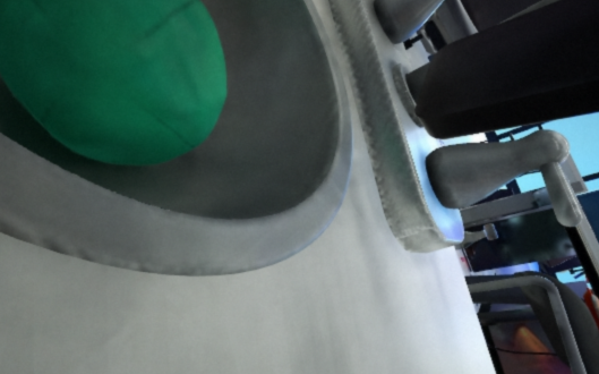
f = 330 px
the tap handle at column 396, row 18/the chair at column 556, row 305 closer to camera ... The tap handle.
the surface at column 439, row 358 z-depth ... 138mm.
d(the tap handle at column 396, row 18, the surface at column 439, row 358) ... 162mm.
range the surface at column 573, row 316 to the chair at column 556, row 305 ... 36mm.
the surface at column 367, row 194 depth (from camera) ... 135mm.
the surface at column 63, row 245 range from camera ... 46mm.
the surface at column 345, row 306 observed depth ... 98mm.
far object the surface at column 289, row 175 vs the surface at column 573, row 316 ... The surface at column 573, row 316.
